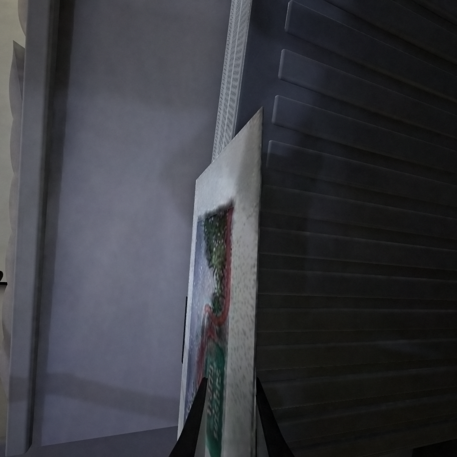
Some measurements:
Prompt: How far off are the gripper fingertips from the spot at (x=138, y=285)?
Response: Distance is 191 millimeters.

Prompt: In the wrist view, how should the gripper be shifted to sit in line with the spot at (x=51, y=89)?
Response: Correction is 191 millimeters left and 227 millimeters up.

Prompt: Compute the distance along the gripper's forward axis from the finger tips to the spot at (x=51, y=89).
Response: The spot at (x=51, y=89) is 114 millimeters ahead.

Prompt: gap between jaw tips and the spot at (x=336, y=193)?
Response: 161 millimeters.

